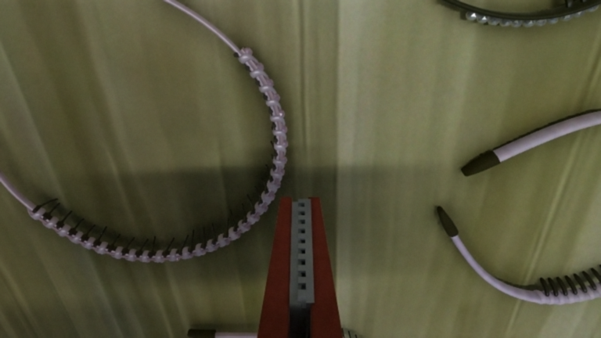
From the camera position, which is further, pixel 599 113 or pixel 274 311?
pixel 599 113

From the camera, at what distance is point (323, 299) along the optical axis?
0.096 metres

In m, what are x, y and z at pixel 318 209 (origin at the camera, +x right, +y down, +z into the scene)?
(0.006, 0.013, 0.124)

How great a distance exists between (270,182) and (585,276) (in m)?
0.211

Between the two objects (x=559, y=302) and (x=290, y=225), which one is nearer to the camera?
(x=290, y=225)

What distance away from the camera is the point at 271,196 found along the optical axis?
7.48 inches

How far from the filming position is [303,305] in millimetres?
96

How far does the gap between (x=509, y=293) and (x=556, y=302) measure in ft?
0.103

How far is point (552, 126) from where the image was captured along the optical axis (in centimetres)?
19.1

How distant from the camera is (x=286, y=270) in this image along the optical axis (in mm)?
103

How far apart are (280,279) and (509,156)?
146mm

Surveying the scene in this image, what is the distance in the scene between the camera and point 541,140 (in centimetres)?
18.9

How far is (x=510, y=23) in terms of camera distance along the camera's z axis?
0.529 ft

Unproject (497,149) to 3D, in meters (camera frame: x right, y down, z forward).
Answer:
(0.099, -0.010, 0.199)

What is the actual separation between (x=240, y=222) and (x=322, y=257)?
98mm

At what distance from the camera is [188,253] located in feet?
0.674

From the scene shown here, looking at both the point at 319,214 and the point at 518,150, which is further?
the point at 518,150
